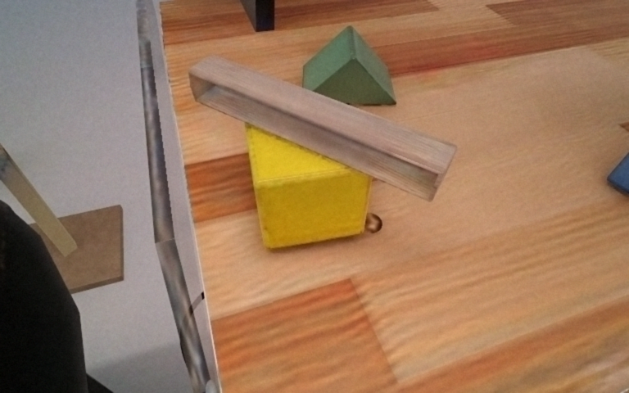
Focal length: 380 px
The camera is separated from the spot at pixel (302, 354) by 91 millimetres.
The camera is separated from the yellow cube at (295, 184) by 90 millimetres.
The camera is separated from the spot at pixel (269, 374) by 87 millimetres.
